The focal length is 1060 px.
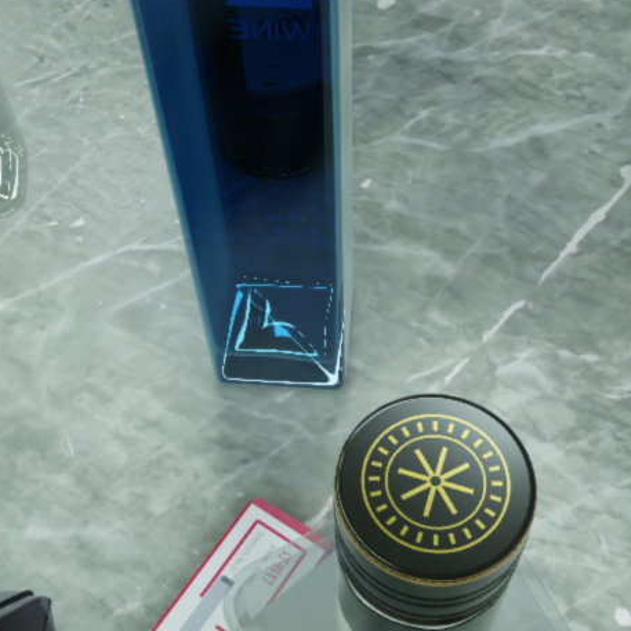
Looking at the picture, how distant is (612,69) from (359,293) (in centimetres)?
20.2

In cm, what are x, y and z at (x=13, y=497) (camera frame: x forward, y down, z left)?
(45.0, 7.7, 12.8)

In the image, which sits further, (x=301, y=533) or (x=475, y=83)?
(x=475, y=83)

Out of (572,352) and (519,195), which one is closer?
(572,352)

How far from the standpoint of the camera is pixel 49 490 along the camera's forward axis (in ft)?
1.48

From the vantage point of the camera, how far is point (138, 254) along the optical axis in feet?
1.69

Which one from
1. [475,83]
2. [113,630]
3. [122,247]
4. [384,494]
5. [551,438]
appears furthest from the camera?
[475,83]

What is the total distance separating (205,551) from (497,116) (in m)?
0.28

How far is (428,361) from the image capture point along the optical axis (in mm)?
479

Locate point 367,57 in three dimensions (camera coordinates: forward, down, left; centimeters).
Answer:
(58.3, -14.3, -2.9)

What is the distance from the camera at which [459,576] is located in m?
0.14

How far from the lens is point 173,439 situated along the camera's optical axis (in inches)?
18.19

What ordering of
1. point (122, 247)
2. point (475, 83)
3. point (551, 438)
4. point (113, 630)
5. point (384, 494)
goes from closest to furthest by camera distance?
point (384, 494) < point (113, 630) < point (551, 438) < point (122, 247) < point (475, 83)

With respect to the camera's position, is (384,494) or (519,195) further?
(519,195)

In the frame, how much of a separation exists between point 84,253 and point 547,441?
237mm

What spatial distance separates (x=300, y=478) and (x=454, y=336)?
9.9cm

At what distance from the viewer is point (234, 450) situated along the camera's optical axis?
1.503ft

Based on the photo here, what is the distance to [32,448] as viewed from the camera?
0.46m

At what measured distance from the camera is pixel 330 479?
45.0 centimetres

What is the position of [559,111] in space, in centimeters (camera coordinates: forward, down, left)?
(55.7, -10.9, -13.0)

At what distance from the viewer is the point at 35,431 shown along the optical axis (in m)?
0.47

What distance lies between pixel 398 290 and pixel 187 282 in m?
0.10

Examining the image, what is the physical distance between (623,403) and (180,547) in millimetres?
201
